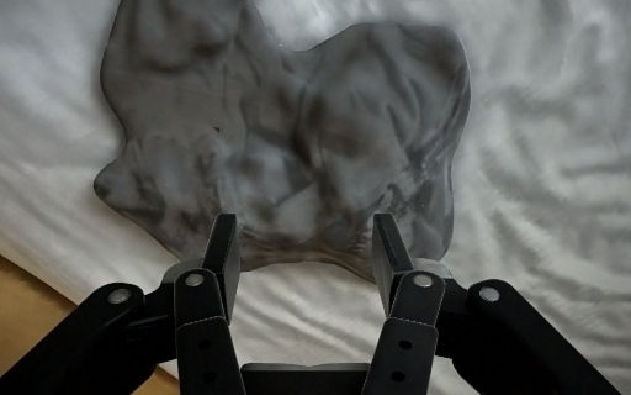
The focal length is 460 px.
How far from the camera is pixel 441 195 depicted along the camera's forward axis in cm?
36.9

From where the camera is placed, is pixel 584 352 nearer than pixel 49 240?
No

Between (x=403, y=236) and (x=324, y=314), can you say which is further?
(x=324, y=314)

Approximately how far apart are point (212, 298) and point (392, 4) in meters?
0.273

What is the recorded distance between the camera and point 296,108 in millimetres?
347

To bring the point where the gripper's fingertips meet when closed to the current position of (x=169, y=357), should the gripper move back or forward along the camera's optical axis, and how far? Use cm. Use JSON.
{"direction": "back", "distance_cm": 4.8}

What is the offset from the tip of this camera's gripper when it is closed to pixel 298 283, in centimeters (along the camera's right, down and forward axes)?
(-1.4, 7.6, 29.8)

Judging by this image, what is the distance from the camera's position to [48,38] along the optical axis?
351 mm

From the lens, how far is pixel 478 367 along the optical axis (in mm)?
128

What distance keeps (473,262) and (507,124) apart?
145 mm

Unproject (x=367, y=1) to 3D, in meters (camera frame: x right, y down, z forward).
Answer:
(0.037, -0.139, 0.323)

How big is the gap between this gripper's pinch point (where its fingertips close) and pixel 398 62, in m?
0.191

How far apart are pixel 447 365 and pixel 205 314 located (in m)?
0.485

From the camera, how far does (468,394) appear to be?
556mm

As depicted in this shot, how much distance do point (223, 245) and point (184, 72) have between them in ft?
0.771

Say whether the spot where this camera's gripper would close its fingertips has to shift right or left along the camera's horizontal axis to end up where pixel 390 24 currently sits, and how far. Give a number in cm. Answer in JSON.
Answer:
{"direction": "right", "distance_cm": 5.5}

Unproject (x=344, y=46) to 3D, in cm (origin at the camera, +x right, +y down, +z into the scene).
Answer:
(2.1, -10.8, 32.7)

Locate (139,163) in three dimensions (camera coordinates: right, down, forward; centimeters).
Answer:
(-15.0, -2.9, 39.0)

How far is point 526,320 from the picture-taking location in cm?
11.2

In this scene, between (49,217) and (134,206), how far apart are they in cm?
10.6

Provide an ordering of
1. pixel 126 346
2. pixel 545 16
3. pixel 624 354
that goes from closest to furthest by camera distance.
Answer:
pixel 126 346, pixel 545 16, pixel 624 354

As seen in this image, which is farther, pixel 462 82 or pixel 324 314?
pixel 324 314

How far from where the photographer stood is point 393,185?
34.5 centimetres

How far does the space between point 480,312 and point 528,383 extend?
1.9 centimetres

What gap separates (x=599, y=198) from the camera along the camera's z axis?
397 mm

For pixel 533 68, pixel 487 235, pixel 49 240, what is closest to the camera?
pixel 533 68

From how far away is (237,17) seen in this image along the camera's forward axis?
0.319m
